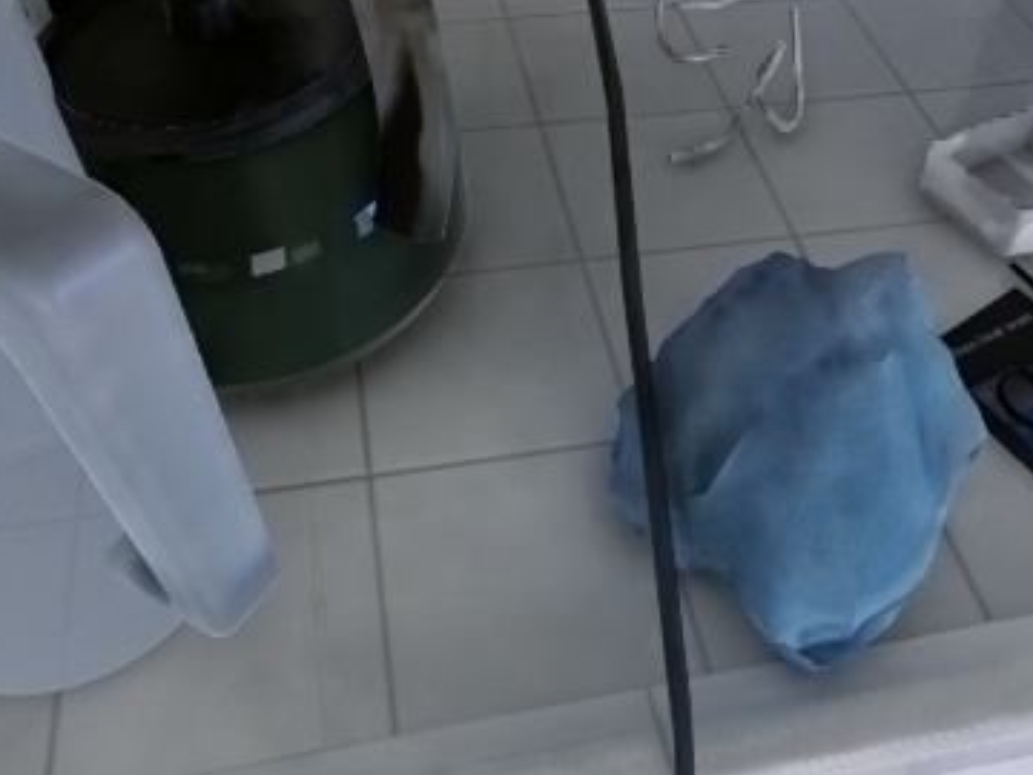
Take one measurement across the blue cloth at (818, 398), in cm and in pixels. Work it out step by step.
Physical span ≈ 13.8 cm
Edges: (801, 255), (850, 656)
Span in the image = sqrt((850 - 801)^2 + (656 - 255)^2) = 404 px
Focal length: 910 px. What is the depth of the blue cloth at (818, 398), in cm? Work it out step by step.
Depth = focal length * physical span / span in the image = 910 * 13.8 / 404 = 31.1 cm
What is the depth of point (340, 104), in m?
0.330
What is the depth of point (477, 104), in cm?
51.5
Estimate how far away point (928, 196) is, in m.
0.482
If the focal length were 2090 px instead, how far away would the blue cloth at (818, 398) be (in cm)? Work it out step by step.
Depth = focal length * physical span / span in the image = 2090 * 13.8 / 404 = 71.4 cm
